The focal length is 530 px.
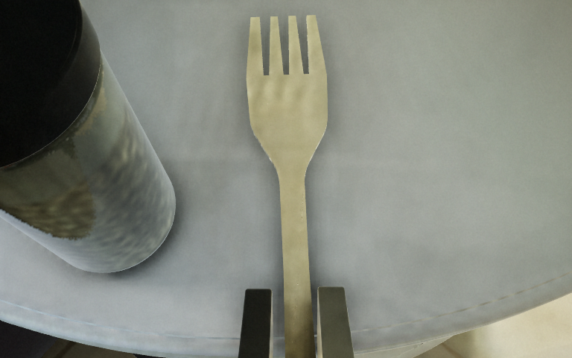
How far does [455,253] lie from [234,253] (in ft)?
0.235

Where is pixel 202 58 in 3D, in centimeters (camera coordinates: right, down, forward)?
(-3.2, -4.6, 20.2)

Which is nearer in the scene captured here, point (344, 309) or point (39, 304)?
point (344, 309)

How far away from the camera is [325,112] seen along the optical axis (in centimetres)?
15.9

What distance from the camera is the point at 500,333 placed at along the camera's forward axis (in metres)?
0.750

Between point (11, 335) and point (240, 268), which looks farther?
point (11, 335)

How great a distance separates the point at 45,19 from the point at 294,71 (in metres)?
0.084

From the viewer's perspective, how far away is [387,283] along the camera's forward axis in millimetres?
167

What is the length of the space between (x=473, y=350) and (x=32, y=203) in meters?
0.743

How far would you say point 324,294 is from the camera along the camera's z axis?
13.7cm

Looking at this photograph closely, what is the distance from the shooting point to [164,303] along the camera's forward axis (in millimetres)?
166

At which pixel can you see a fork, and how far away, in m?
[275, 111], 0.159 m

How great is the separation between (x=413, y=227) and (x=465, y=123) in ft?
0.147

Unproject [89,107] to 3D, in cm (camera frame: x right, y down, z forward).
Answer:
(-3.9, -1.4, 10.4)

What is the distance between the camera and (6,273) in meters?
0.171

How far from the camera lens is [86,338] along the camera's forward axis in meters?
0.166

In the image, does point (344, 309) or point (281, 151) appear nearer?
point (344, 309)

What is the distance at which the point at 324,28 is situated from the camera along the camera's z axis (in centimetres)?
20.7
